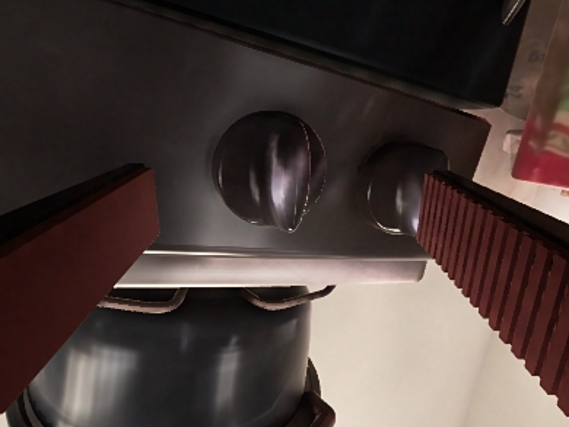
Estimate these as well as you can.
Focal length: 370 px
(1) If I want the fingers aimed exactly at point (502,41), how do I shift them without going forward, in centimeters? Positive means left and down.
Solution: (-10.7, -5.5)
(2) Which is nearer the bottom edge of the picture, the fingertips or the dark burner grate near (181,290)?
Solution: the dark burner grate near (181,290)
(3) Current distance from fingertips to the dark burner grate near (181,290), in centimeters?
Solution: 14.7
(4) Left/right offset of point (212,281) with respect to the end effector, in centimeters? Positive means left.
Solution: 3.7
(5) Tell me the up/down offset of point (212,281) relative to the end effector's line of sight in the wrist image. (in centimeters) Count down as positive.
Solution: 5.6
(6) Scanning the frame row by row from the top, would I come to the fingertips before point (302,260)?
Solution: yes
